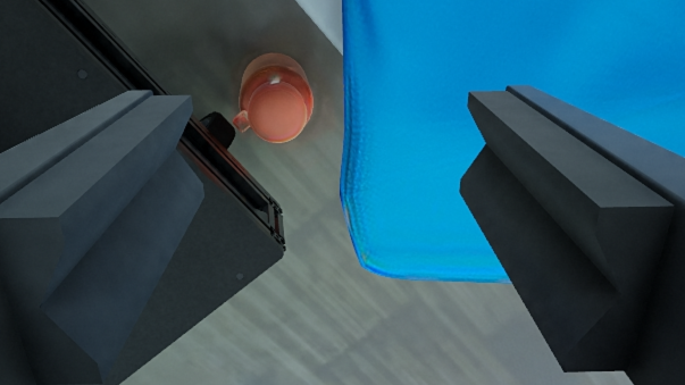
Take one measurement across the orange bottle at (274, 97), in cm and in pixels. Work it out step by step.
Real span: about 11.5 cm
Endpoints: (239, 90), (313, 106)
Span in the image = sqrt((313 - 239)^2 + (106 - 90)^2) = 76 px
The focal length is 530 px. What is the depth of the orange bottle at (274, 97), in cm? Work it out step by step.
Depth = focal length * real span / span in the image = 530 * 11.5 / 76 = 80.2 cm
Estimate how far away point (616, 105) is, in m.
0.23
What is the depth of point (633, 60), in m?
0.22
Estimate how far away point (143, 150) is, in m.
0.07
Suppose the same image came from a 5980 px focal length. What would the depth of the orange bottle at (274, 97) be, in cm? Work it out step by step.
Depth = focal length * real span / span in the image = 5980 * 11.5 / 76 = 904.9 cm
